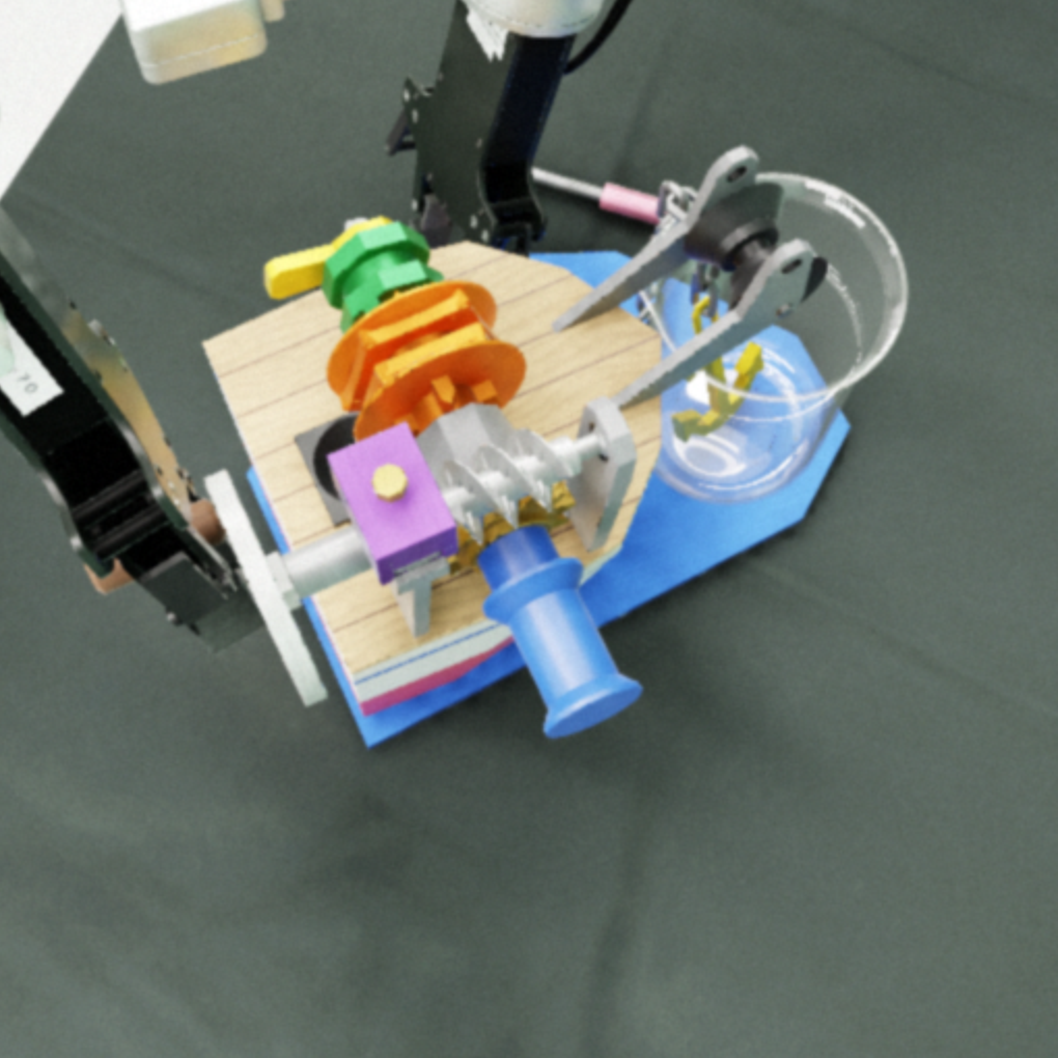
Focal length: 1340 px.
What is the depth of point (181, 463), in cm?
61.8
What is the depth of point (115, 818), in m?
0.578
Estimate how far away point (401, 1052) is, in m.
0.548
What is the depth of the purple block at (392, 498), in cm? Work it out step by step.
Physical size: about 3.6 cm
Edges: (365, 439), (420, 559)
Size in the image = sqrt((420 - 365)^2 + (559 - 439)^2) = 132 px
Distance = focal length * physical size / size in the image = 1340 * 3.6 / 132 = 36.5 cm
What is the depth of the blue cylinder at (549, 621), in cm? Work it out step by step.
Physical size: about 6.4 cm
Edges: (506, 535), (599, 721)
Size in the image = sqrt((599 - 506)^2 + (721 - 535)^2) = 208 px
Distance = focal length * physical size / size in the image = 1340 * 6.4 / 208 = 41.2 cm
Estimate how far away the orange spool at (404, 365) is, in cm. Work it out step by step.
Physical size: about 5.7 cm
Edges: (332, 388), (496, 336)
Size in the image = sqrt((496 - 332)^2 + (388 - 336)^2) = 172 px
Distance = focal length * physical size / size in the image = 1340 * 5.7 / 172 = 44.4 cm
